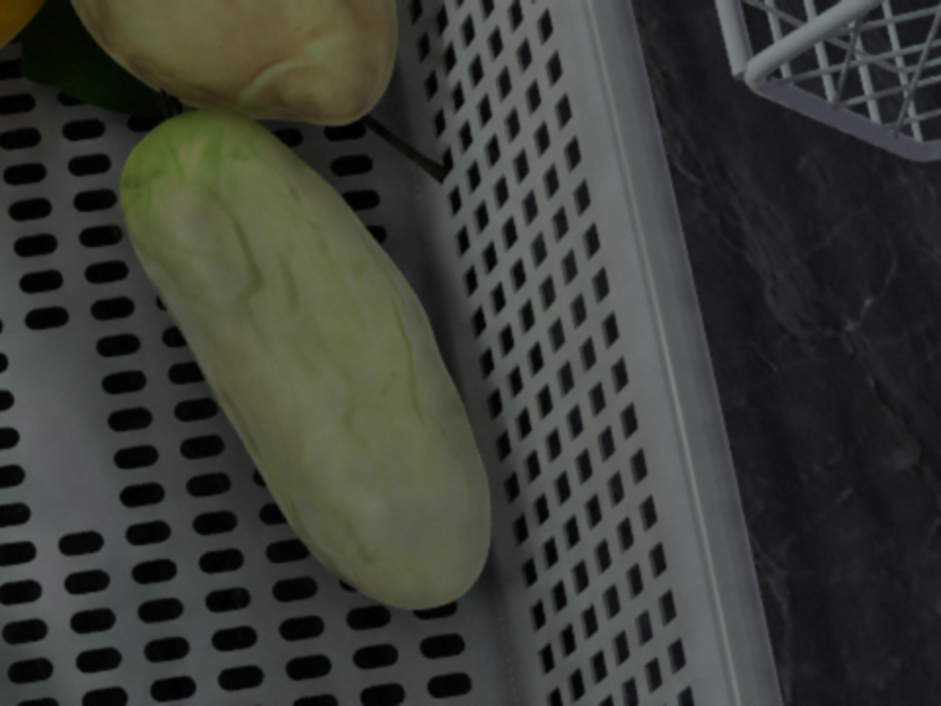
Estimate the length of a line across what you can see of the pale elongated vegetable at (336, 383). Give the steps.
True size: about 14.2 cm
Edge pixels: (161, 88), (462, 595)
Size in pixels = sqrt((462 - 161)^2 + (595 - 88)^2) = 590 px
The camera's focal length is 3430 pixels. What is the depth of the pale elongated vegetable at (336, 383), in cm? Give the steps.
Distance = focal length * true size / size in pixels = 3430 * 14.2 / 590 = 82.6 cm
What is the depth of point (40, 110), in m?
0.84
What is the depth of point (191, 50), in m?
0.79
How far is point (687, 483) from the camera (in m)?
0.71
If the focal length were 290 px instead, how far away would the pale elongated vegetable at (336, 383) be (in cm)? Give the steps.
Distance = focal length * true size / size in pixels = 290 * 14.2 / 590 = 7.0 cm
